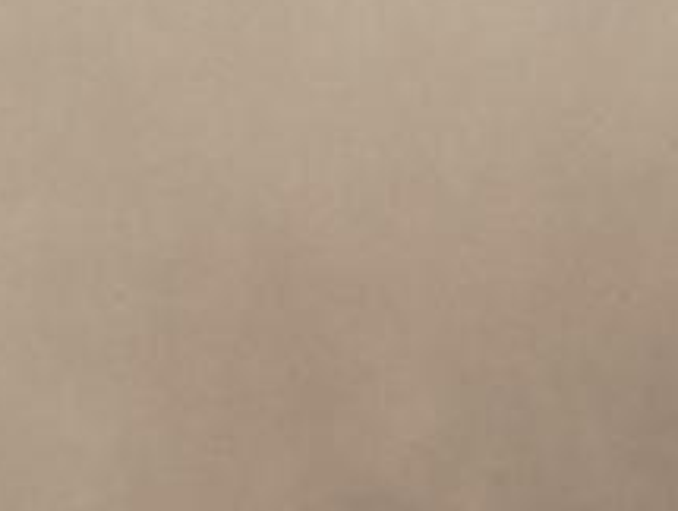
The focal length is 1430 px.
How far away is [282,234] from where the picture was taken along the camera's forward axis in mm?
121

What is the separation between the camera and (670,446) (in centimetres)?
13.0

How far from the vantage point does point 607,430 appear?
0.425 ft

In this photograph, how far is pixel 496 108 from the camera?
11.5 cm

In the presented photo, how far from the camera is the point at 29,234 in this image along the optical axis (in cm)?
12.2

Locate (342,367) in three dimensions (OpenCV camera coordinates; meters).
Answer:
(0.000, 0.010, 0.127)

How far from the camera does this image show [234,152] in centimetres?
11.8

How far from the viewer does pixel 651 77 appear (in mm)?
113

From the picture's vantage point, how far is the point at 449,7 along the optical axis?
111 mm

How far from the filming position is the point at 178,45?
0.372ft
